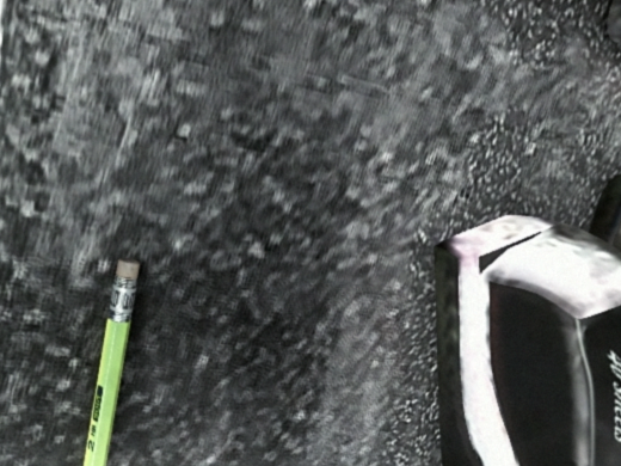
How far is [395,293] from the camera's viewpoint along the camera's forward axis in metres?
0.248

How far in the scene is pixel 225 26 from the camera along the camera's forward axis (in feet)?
0.590

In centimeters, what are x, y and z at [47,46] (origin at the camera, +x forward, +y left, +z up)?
(15.0, 7.2, 5.1)

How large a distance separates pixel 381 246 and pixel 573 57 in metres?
0.118

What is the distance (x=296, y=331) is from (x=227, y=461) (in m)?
0.057

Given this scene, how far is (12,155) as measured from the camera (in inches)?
5.91

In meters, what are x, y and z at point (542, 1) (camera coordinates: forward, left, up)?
(0.256, -0.087, 0.090)

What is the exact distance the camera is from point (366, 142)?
22.1cm

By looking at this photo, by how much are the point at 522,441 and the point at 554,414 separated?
2.2 cm

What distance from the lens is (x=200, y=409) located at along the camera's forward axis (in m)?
0.205

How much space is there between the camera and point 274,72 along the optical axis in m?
0.193

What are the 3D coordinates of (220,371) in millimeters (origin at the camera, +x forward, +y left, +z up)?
(206, 34, -50)

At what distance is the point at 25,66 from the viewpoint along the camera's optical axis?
0.148 metres

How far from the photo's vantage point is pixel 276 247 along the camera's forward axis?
0.685 feet

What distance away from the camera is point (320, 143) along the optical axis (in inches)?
8.26
